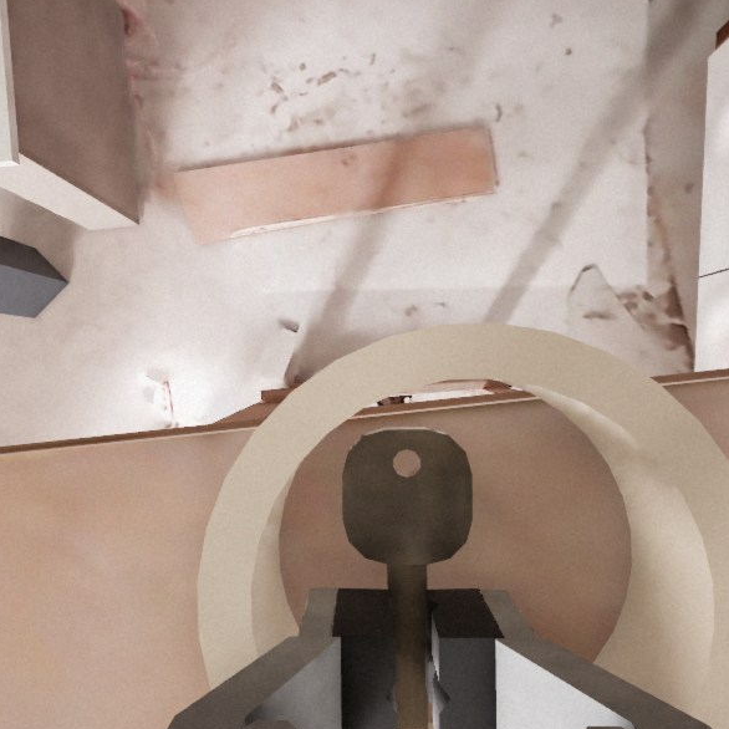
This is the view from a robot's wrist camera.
Q: Is the small key at 399,523 nearer the camera than the pinkish-brown plank at 399,178, or is it the reverse?
[1] the small key [2] the pinkish-brown plank
A: 1
Q: Is point 125,51 nearer the camera than point 429,329, or is it the reverse?
[1] point 429,329 [2] point 125,51
A: 1
Q: Is point 601,355 nearer the camera than point 179,520, or is it the reverse?
[1] point 179,520 [2] point 601,355
A: 2
Q: depth of point 401,515
[1] 7.8 centimetres [2] 20.0 centimetres [3] 12.5 centimetres
A: 1
Q: Depth of point 638,640 from the viewer?
[1] 5.3 centimetres [2] 8.5 centimetres [3] 3.3 centimetres
A: 2
Q: Say the depth of point 365,401.
[1] 7.1 centimetres [2] 11.0 centimetres [3] 4.6 centimetres [4] 3.0 centimetres
A: 1
Q: Can you estimate how far the small key at 399,523 is from the pinkish-brown plank at 399,178?
[1] 121.9 centimetres [2] 56.1 centimetres [3] 264.9 centimetres [4] 25.9 centimetres
A: 1
